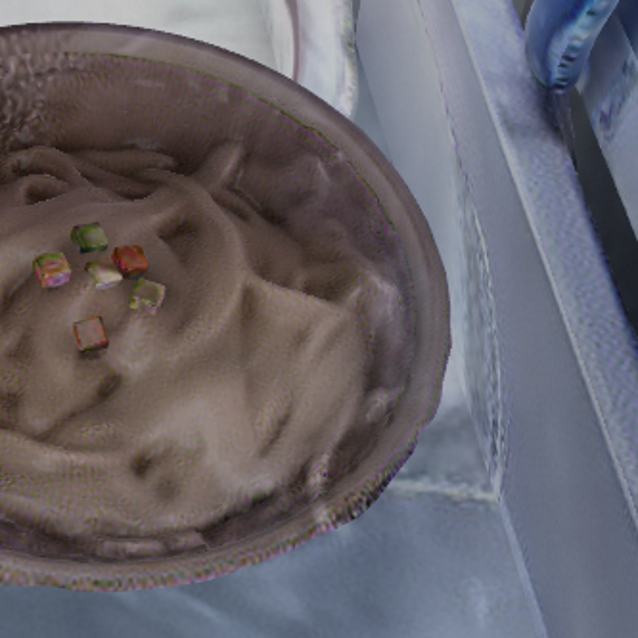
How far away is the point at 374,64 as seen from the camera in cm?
88.1

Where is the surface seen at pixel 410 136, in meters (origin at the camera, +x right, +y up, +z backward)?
(0.035, 0.068, -0.839)

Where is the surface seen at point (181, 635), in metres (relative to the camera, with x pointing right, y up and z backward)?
(-0.046, -0.104, -0.732)

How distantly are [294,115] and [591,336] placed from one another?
0.116 metres

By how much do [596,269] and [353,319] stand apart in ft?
0.398

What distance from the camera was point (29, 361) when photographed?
22.83 inches

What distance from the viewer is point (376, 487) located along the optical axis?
0.569 metres

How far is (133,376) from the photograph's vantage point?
0.583m

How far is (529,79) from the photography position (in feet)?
2.449

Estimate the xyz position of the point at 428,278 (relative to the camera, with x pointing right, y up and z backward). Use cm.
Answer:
(3.0, 1.1, -61.3)

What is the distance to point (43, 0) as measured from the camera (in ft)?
2.678

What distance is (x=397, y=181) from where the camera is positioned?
0.633 metres

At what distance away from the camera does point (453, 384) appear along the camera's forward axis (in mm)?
809

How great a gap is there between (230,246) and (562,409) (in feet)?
0.472

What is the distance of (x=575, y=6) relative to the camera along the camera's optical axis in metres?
0.656
